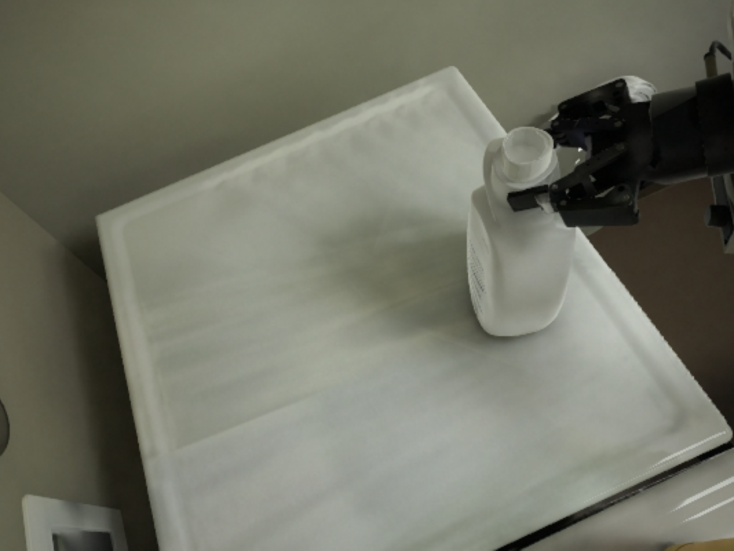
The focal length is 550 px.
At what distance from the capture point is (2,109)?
840 millimetres

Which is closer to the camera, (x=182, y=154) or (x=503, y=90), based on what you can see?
(x=182, y=154)

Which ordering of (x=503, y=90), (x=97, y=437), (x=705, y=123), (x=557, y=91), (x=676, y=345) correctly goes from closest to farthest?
1. (x=705, y=123)
2. (x=97, y=437)
3. (x=503, y=90)
4. (x=557, y=91)
5. (x=676, y=345)

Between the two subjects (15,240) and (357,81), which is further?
(357,81)

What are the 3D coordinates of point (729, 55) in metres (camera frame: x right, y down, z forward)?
(0.330, -0.201, 0.517)

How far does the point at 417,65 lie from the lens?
1.124m

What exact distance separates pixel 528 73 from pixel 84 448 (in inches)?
46.46

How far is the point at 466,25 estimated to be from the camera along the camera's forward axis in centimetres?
109.3

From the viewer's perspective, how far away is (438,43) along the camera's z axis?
3.610ft

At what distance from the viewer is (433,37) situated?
3.555 feet

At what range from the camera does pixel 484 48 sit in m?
1.164

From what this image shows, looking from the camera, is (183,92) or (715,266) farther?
(715,266)

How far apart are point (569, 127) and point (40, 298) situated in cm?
87.1

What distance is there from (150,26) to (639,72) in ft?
4.007

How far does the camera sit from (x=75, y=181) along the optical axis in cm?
100.2

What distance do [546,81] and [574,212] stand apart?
1.000 m

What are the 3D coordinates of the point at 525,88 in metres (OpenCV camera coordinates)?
(0.374, -0.443, 1.323)

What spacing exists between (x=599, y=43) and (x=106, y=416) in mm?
1322

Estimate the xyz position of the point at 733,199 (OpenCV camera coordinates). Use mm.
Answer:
(299, -63, 463)

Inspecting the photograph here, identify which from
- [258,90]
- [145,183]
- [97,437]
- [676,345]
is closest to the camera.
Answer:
[97,437]

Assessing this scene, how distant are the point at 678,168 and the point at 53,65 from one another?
84.8cm

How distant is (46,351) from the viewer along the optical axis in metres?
0.863

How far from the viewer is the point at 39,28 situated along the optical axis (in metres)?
0.770
